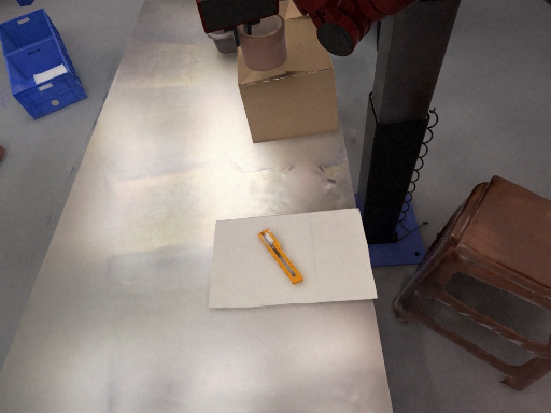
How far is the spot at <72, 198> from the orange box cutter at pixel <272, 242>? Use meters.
about 0.612m

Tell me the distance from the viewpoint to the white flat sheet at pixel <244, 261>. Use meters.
about 0.837m

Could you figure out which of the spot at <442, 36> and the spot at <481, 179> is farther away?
the spot at <481, 179>

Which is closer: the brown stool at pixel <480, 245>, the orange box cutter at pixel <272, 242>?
the orange box cutter

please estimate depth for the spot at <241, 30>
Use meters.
about 0.747m

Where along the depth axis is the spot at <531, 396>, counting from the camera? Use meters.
about 1.315m

